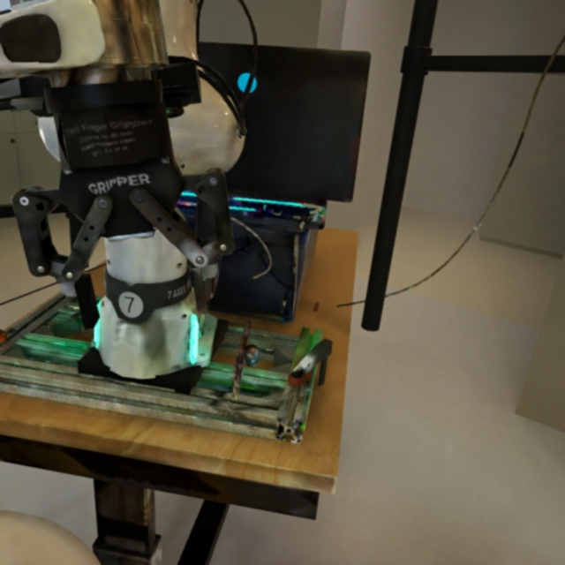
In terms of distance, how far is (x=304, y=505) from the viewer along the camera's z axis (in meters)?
0.690

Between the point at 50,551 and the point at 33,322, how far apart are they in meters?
0.708

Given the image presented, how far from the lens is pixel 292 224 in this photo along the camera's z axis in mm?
958

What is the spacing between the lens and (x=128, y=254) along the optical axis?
67.6cm

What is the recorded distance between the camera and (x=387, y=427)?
2.095 meters

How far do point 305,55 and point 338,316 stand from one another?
50.8 cm

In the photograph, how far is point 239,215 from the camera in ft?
3.156

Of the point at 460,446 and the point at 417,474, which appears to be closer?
the point at 417,474

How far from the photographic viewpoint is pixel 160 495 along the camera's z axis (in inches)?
65.60

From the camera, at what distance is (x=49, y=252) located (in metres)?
0.375

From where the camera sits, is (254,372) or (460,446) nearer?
(254,372)

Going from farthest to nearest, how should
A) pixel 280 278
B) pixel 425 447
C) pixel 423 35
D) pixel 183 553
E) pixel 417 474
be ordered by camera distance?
pixel 425 447 → pixel 417 474 → pixel 183 553 → pixel 280 278 → pixel 423 35

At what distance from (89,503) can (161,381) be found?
3.661 feet

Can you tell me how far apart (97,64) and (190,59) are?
154 mm

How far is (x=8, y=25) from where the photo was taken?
258mm

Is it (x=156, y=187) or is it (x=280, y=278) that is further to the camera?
(x=280, y=278)

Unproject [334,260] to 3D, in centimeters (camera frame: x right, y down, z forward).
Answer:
(14.0, -5.9, 141.2)

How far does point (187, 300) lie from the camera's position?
2.471ft

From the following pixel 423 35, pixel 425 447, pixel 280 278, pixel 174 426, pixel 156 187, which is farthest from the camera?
pixel 425 447

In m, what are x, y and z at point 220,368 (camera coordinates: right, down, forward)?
(-0.096, 0.132, 0.799)

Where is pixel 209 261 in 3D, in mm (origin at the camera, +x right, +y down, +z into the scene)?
(-53, -15, 378)

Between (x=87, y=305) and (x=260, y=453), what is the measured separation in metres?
0.390

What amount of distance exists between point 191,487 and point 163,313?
24.0 cm
